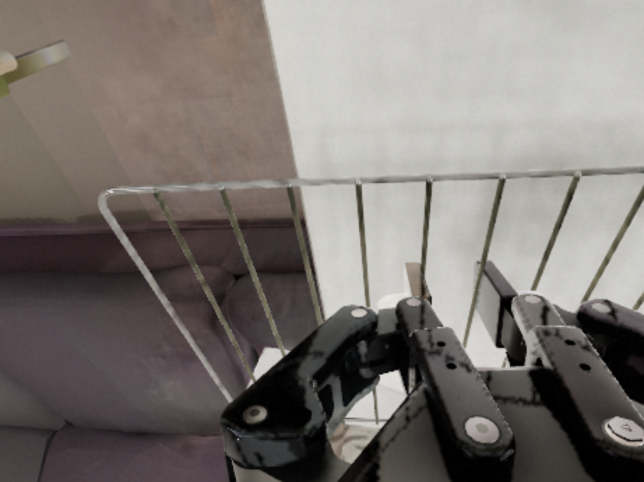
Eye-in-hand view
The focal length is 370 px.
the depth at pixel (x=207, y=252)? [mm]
Depth: 1014 millimetres.

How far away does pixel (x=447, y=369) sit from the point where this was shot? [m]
0.08 metres.

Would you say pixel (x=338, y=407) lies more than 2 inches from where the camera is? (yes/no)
yes

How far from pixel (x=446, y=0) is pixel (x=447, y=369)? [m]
My estimate is 0.11 metres.

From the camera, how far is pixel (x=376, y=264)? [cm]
Around 20 centimetres.

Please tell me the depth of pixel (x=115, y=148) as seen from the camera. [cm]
Roughly 107 centimetres from the viewpoint.

